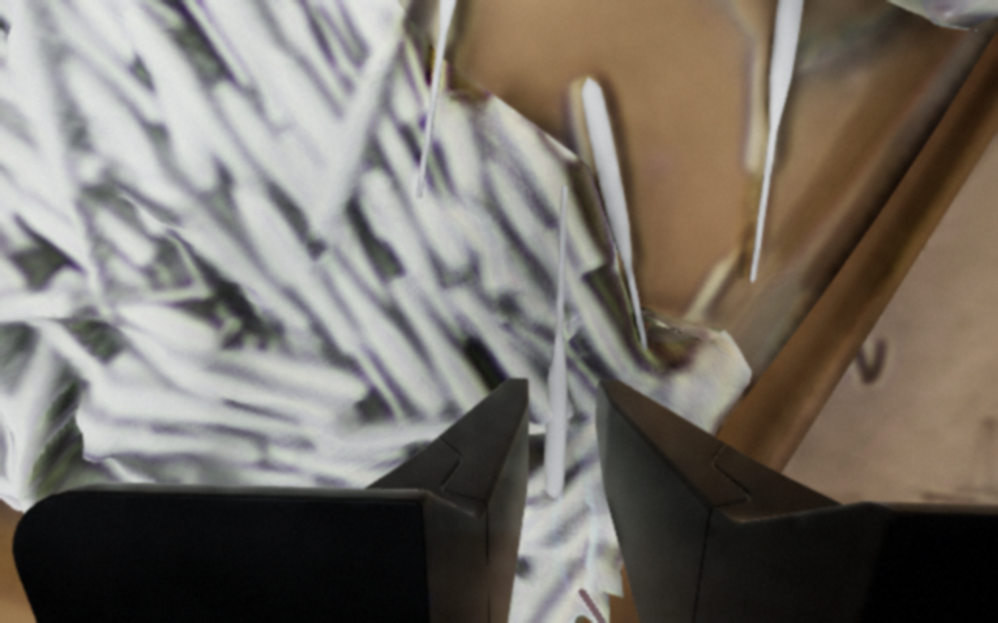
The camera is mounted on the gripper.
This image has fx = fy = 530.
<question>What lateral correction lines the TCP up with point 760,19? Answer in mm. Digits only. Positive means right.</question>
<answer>50</answer>
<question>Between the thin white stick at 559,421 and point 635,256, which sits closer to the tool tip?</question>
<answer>thin white stick at 559,421</answer>
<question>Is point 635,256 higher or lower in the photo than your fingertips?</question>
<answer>higher</answer>
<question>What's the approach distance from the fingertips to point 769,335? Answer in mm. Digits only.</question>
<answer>52</answer>
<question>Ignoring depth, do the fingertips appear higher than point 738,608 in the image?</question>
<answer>yes</answer>
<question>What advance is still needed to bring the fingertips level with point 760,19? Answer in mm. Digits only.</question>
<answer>55</answer>
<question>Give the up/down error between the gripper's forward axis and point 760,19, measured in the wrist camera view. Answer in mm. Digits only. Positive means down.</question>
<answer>-79</answer>
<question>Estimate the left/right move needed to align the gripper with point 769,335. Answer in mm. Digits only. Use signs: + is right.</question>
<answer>64</answer>
